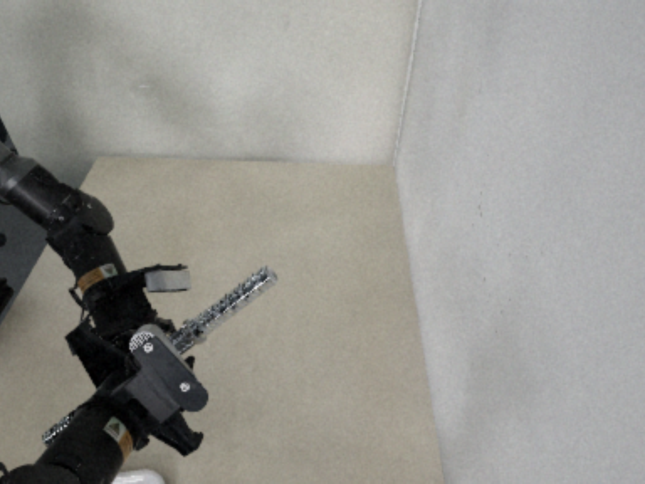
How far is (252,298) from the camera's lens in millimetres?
519

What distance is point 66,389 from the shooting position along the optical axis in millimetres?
720

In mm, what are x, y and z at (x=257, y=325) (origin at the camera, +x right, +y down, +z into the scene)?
(-109, 140, 815)

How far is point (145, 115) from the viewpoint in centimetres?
106.9

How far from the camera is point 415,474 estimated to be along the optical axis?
2.140ft

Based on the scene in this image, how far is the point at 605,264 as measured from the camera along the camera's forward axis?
12.28 inches

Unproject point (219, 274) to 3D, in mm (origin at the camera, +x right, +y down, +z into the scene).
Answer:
(-191, 60, 892)

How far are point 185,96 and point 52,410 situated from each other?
2.173 ft

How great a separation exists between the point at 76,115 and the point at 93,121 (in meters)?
0.04

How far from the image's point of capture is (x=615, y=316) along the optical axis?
301mm

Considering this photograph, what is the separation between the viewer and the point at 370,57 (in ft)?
3.18

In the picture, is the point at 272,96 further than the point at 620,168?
Yes

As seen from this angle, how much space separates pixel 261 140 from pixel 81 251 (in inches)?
24.21

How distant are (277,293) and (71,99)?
0.65 metres

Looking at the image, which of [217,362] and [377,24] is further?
[377,24]

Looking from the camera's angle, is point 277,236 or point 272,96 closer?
point 277,236

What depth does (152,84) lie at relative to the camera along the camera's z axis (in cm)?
101.8
